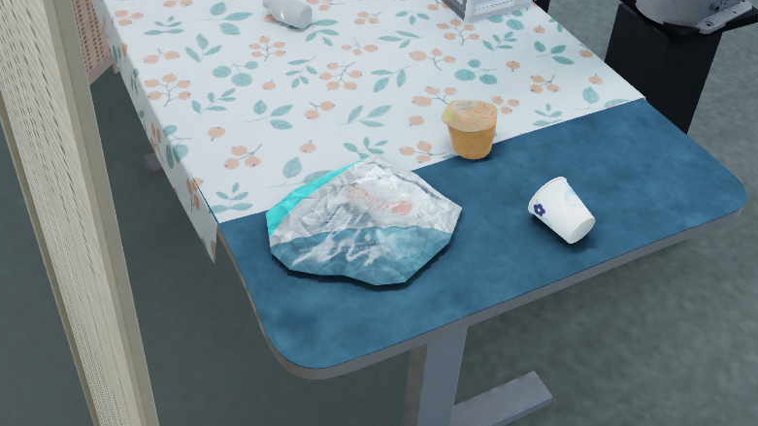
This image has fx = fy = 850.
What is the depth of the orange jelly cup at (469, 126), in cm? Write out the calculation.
Actual size ≈ 9.0 cm
Edges: (469, 100), (469, 158)
Size in the image = 158 - 100 = 58 px
Depth = focal length × actual size / size in the image = 850 × 9.0 / 58 = 131.9 cm
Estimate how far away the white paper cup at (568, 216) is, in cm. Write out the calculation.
Actual size ≈ 8.9 cm
Edges: (540, 188), (586, 234)
Size in the image = √((586 - 540)² + (234 - 188)²) = 65 px
Depth = focal length × actual size / size in the image = 850 × 8.9 / 65 = 116.4 cm
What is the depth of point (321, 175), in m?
1.195
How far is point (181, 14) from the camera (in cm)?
150.2
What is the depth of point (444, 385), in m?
1.534
